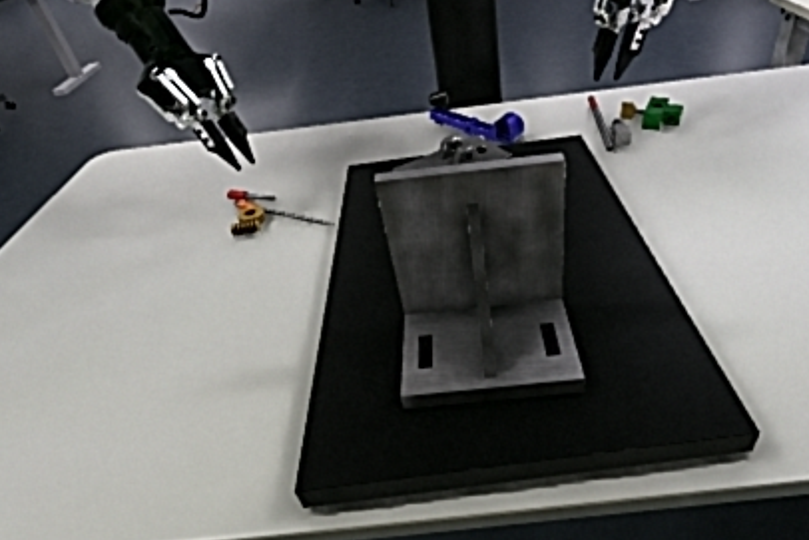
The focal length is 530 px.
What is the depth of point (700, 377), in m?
0.351
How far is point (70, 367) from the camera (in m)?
0.454
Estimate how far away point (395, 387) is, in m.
0.372
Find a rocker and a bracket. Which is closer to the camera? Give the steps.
Rocker: pixel (497, 130), depth: about 67.2 cm
Bracket: pixel (467, 283), depth: about 39.0 cm
Compare the depths: 39.0 < 67.2
Answer: bracket
